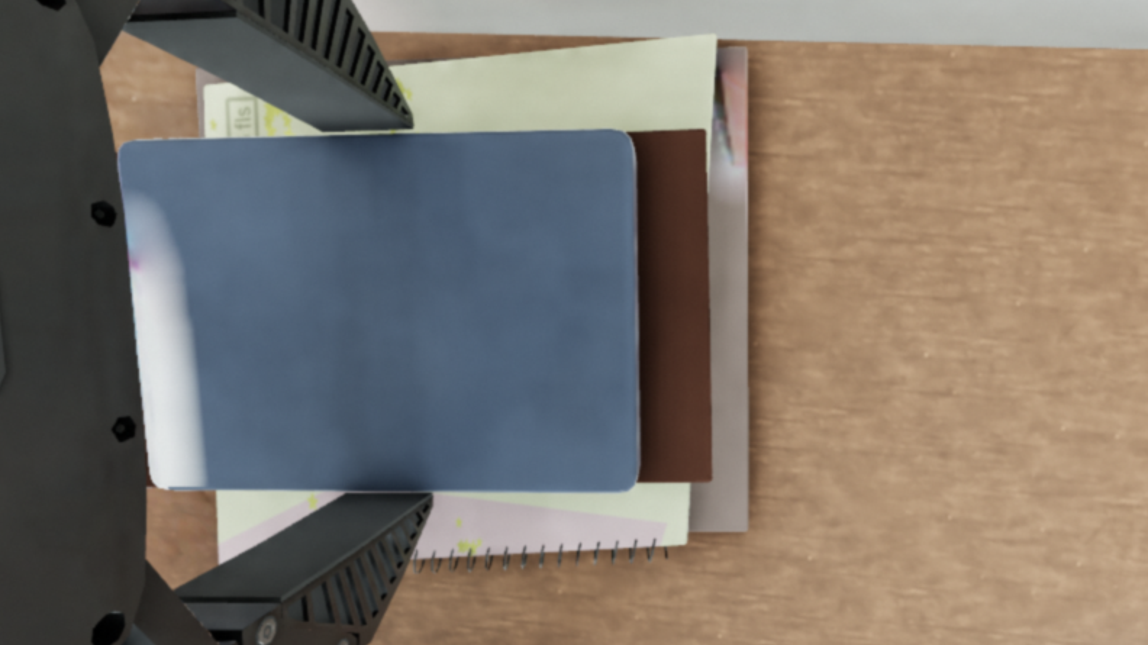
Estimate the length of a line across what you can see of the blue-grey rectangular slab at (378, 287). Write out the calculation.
True size ≈ 10.4 cm
Opposite edges: (376, 133), (381, 491)
Apparent size = √((381 − 376)² + (491 − 133)²) = 358 px
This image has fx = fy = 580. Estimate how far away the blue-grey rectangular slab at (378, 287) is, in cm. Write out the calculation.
Distance from the camera = focal length × true size ÷ apparent size = 580 × 10.4 ÷ 358 = 16.8 cm
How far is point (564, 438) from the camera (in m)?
0.170
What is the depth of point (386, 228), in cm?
16.6
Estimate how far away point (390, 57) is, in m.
0.252
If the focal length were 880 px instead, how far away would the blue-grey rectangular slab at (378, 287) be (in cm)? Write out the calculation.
Distance from the camera = focal length × true size ÷ apparent size = 880 × 10.4 ÷ 358 = 25.6 cm
